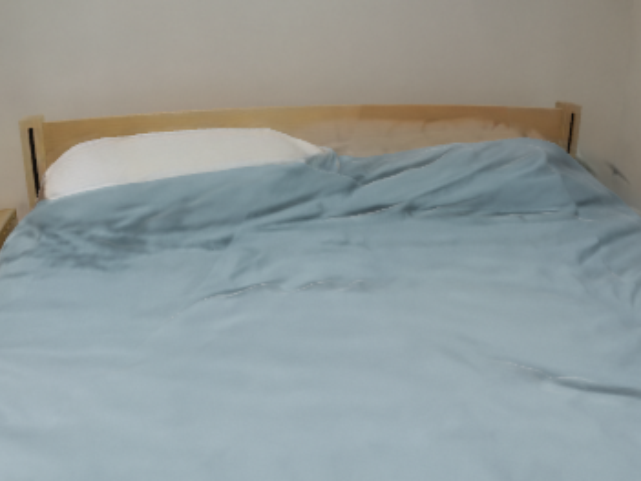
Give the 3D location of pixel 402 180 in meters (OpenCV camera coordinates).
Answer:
(0.178, -0.132, 1.476)

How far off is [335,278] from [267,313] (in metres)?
0.192

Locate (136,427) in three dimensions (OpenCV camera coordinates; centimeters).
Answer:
(-22.0, 21.9, 76.7)

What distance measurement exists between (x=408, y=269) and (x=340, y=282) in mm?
136

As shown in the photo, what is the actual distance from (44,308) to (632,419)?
2.953 feet

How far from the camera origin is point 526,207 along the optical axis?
1.456m

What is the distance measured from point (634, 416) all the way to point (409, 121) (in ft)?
4.036

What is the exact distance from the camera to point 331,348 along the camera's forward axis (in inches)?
37.60

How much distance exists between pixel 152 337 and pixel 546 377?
0.579m

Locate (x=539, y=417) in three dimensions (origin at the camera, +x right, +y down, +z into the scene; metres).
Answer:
(0.269, 0.212, 0.782)

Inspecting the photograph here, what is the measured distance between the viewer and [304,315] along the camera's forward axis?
1.031 m

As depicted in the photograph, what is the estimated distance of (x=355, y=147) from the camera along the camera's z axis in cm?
185.2

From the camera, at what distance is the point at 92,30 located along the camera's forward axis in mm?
1766

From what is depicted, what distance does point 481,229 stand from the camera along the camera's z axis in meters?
1.345

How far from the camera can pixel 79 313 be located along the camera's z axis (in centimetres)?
104.3

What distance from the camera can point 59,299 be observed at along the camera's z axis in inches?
42.78

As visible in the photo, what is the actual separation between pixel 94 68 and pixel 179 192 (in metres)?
0.715

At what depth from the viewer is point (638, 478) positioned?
676mm
